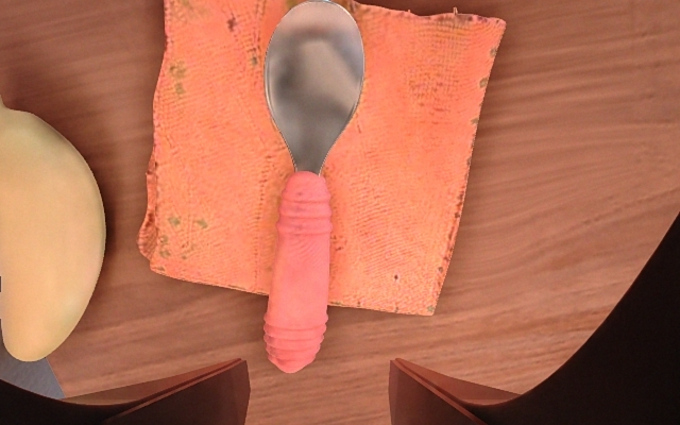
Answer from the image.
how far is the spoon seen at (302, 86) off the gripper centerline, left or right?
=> Left: 0.7 centimeters.
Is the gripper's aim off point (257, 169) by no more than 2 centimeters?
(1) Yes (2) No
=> 2
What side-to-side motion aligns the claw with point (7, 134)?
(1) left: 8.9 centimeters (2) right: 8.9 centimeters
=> 1
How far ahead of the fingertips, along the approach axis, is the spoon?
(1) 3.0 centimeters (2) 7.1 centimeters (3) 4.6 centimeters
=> 2
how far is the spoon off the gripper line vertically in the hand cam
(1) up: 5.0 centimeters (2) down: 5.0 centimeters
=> 1
